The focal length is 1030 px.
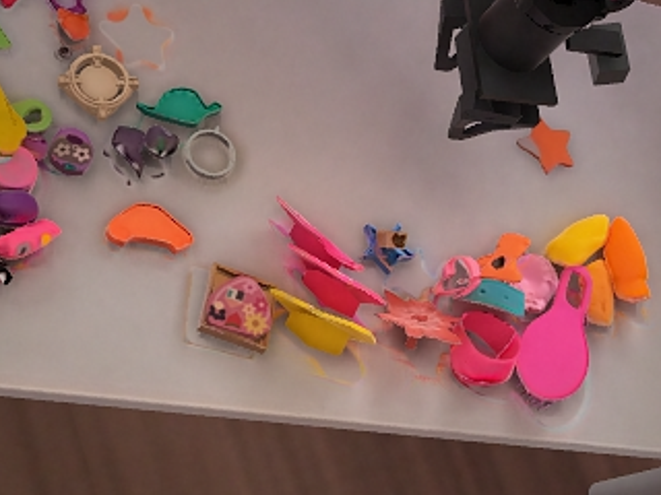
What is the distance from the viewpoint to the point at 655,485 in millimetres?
1500

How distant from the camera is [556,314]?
2.951ft

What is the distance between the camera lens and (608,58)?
815mm

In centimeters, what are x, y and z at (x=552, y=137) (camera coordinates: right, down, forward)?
(21.0, -10.4, 99.1)

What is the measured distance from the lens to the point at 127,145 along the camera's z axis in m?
0.802

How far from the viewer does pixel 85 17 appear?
83.3 cm

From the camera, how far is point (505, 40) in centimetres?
75.9

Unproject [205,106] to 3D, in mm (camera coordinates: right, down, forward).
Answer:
(-103, -117, 851)

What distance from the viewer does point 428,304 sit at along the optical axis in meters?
0.864

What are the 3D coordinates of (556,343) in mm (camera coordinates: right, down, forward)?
(192, 82, 888)

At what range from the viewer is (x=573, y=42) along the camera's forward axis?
79.5 cm

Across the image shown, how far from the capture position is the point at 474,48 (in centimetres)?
77.8

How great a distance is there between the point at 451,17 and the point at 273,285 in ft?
0.829

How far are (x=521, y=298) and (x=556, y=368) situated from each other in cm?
6.7
